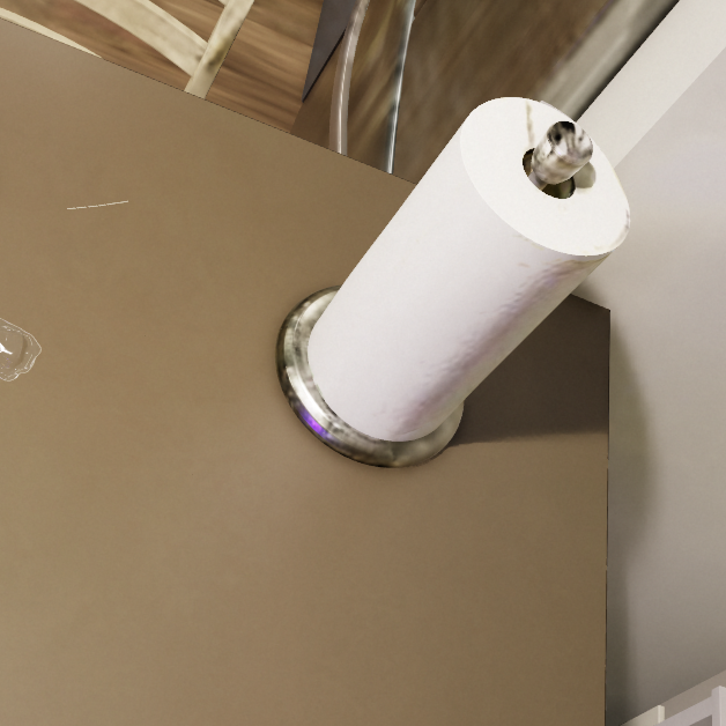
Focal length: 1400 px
Question: What distance separates the wooden chair at (x=238, y=0) from the camera, in millimetres?
Answer: 1383 millimetres

Question: What's the as-the-crow-flies distance from the white paper towel roll at (x=400, y=378) to the point at (x=214, y=718), in millimetres?
Answer: 293 millimetres

Question: Would you say the white paper towel roll at (x=400, y=378) is behind the point at (x=368, y=171), depth-wise, from the camera's view?
Answer: no

Question: is the metal paper towel holder at (x=286, y=361) closer than 500 millimetres to the camera
Answer: no

